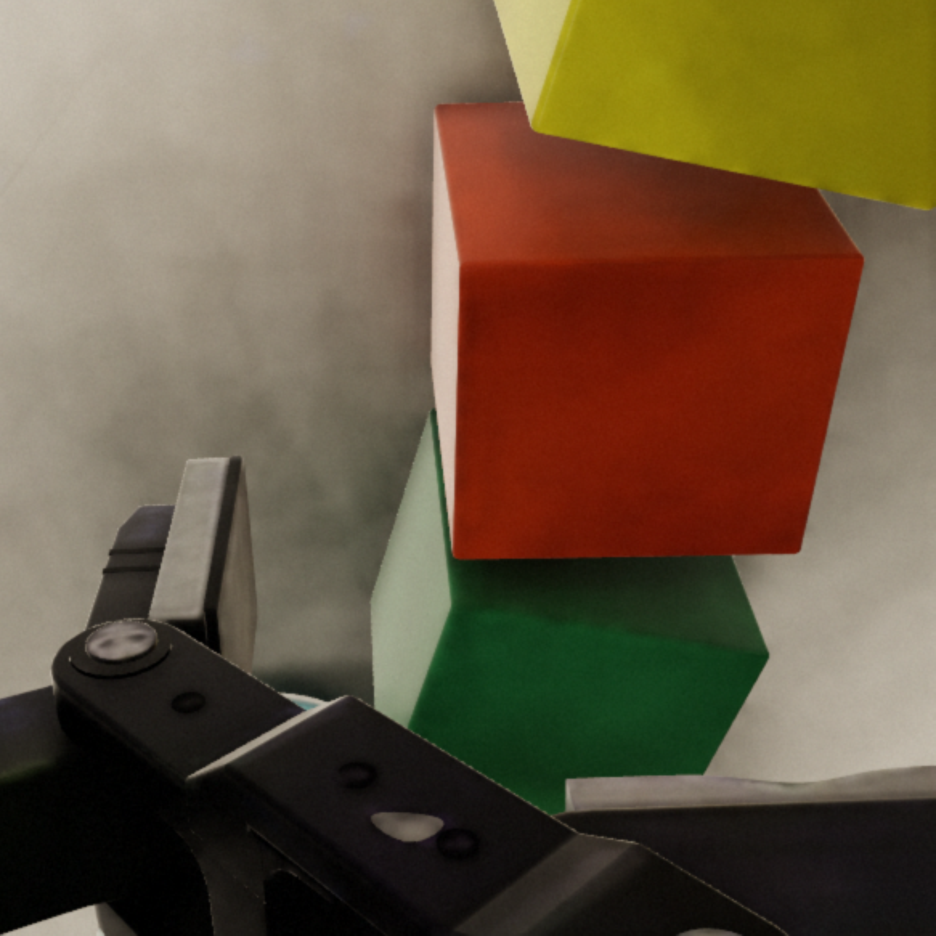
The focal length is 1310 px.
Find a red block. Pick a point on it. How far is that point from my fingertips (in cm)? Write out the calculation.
Where the fingertips would meet: pixel (592, 468), depth ≈ 16.6 cm
Red block: pixel (655, 405), depth ≈ 17.0 cm
Ahead = object depth - fingertip depth = 17.0 - 16.6 = 0.4 cm
Right of the fingertips ≈ 0.9 cm
Down from the fingertips ≈ -0.8 cm
Total distance = √(ahead² + right² + down²) = √(0.4² + 0.9² + (-0.8)²) = 1.3 cm
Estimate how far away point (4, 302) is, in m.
0.221
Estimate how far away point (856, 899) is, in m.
0.079
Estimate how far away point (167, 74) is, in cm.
19.9
